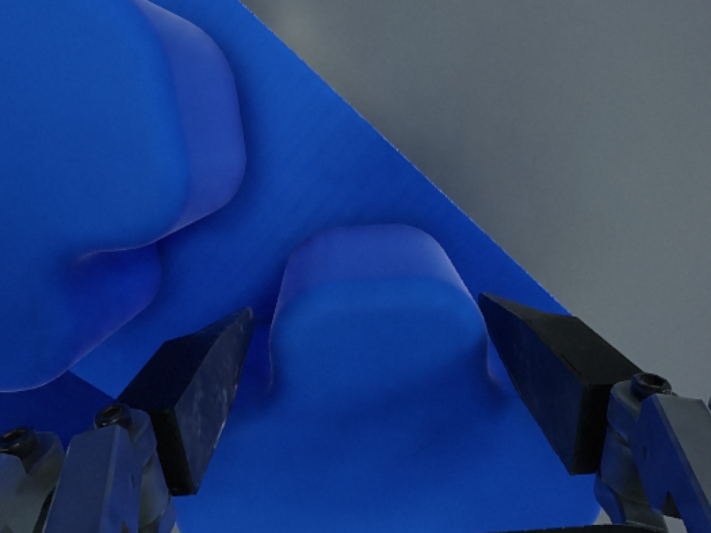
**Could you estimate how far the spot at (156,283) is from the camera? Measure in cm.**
14.8 centimetres.

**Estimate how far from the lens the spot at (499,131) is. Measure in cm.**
28.2 centimetres.

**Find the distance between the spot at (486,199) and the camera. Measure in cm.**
29.6 centimetres.

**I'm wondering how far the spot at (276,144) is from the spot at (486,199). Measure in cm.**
20.0 centimetres.

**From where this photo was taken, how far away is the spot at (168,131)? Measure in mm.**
87 millimetres.

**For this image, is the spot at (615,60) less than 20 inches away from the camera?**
Yep.

